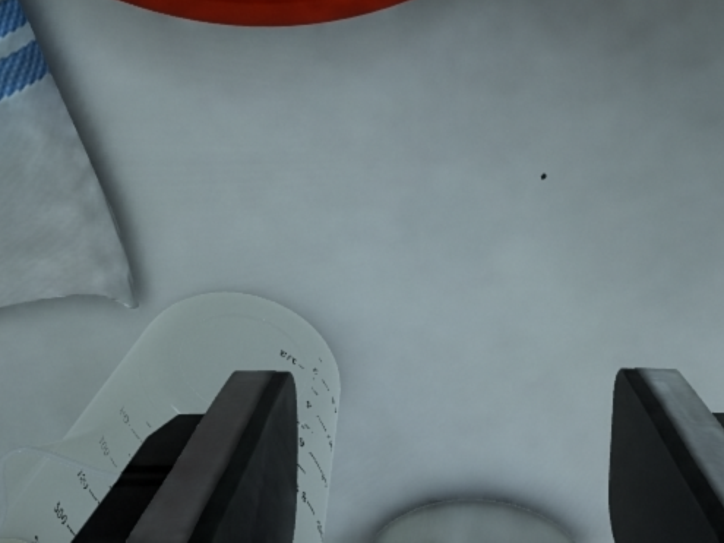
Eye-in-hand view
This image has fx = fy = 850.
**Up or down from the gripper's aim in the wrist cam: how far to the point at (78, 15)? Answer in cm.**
5.3 centimeters up

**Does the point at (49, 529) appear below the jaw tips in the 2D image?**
yes

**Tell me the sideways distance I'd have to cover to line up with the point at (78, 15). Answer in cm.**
9.9 centimeters left

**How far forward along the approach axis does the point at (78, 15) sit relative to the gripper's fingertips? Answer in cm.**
14.0 centimeters

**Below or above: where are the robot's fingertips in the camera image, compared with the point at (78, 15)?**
below

